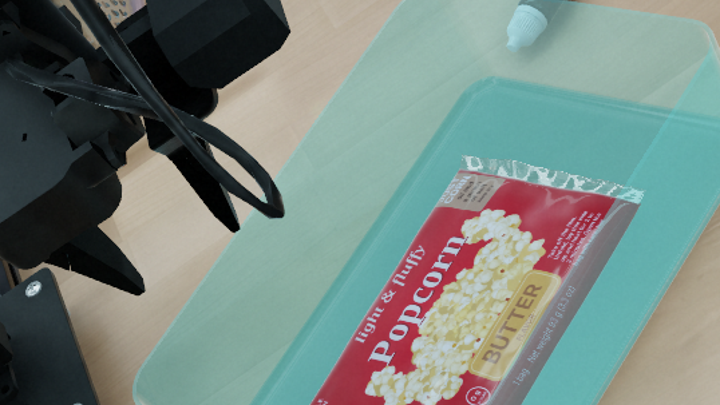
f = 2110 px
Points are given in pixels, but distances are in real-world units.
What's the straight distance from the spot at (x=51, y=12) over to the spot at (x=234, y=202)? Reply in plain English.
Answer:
The distance of the spot at (x=51, y=12) from the spot at (x=234, y=202) is about 359 mm.
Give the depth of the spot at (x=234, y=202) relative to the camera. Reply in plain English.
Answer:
The spot at (x=234, y=202) is at a depth of 1085 mm.
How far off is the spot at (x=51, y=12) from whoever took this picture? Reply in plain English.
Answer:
From the viewpoint of this photo, the spot at (x=51, y=12) is 735 mm away.
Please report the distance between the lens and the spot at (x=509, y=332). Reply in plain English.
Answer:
From the lens, the spot at (x=509, y=332) is about 906 mm away.
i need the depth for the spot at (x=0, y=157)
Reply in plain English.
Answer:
From the lens, the spot at (x=0, y=157) is about 694 mm away.
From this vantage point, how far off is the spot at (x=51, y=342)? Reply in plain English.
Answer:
The distance between the lens and the spot at (x=51, y=342) is 1045 mm.
